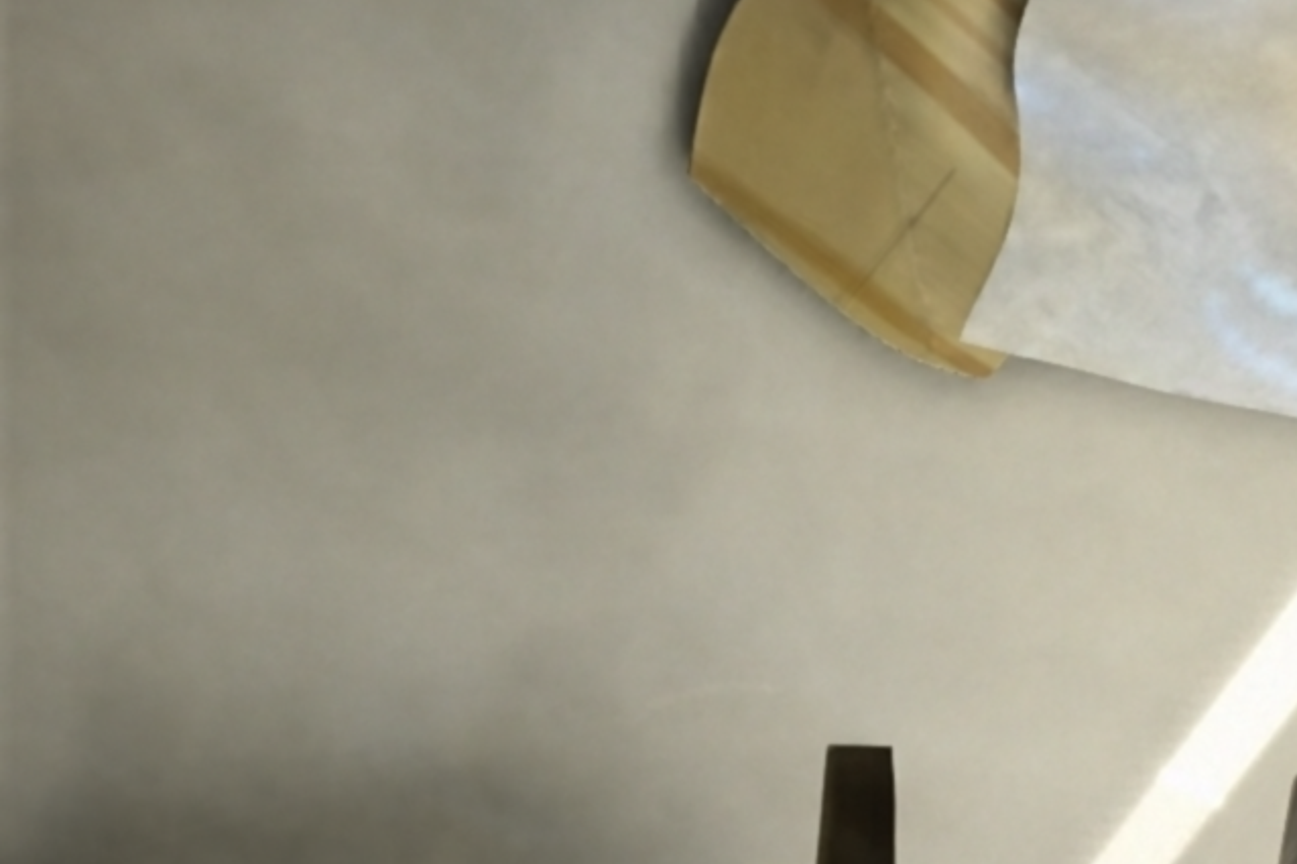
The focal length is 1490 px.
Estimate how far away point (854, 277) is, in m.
0.237
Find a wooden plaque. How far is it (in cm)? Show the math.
Location: (907, 175)
Edges: (703, 85), (1020, 127)
Size in pixels = √((1020 - 703)² + (127 - 85)²) = 320 px
Actual size ≈ 4.8 cm
Depth = focal length · actual size / size in pixels = 1490 · 4.8 / 320 = 22.4 cm
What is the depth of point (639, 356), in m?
0.253
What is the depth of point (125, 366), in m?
0.254
